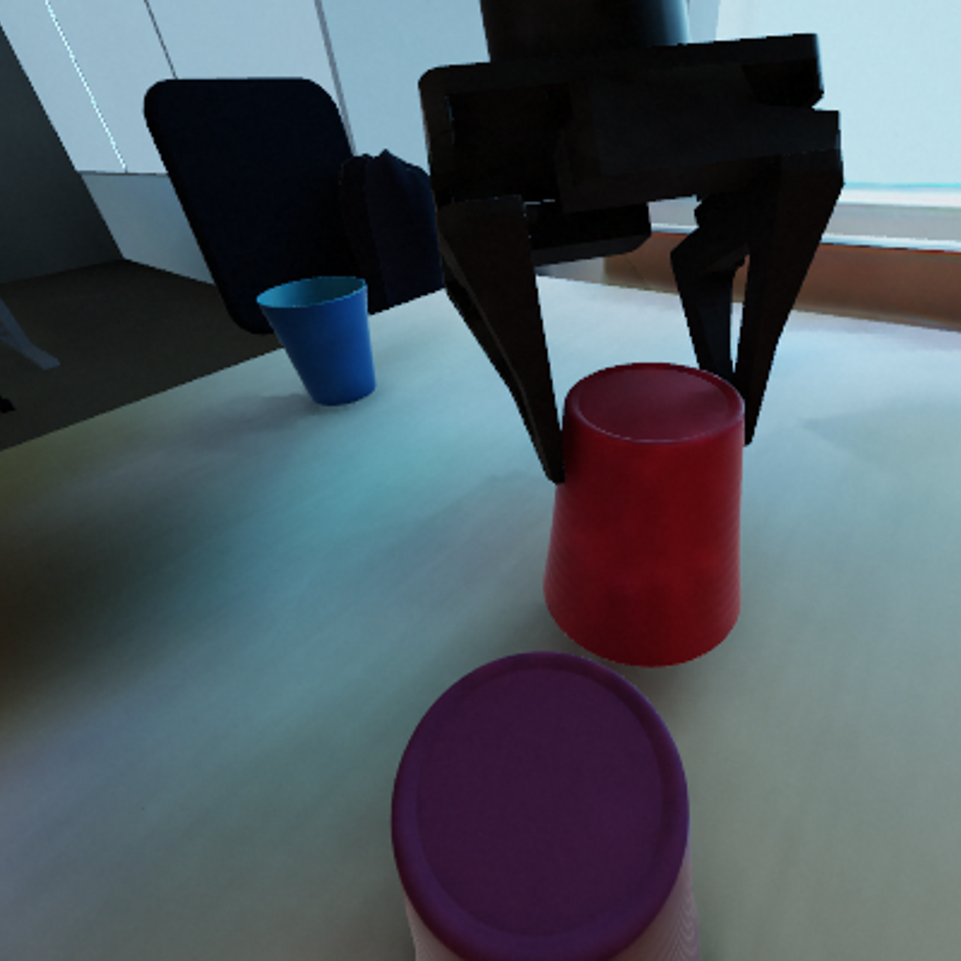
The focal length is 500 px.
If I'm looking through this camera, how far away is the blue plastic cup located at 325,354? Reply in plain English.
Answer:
I'd estimate 36.7 cm.
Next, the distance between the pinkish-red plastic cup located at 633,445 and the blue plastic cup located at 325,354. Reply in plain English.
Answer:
Close to 30.8 cm.
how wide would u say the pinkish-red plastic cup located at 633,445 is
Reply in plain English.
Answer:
5.9 cm or so.
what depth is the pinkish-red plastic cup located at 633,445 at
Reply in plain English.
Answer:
The camera is 13.2 cm from the pinkish-red plastic cup located at 633,445.
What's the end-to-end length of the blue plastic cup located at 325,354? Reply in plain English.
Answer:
It comes to about 10.3 cm.
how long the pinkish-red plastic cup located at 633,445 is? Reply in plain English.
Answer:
Probably 10.2 cm.
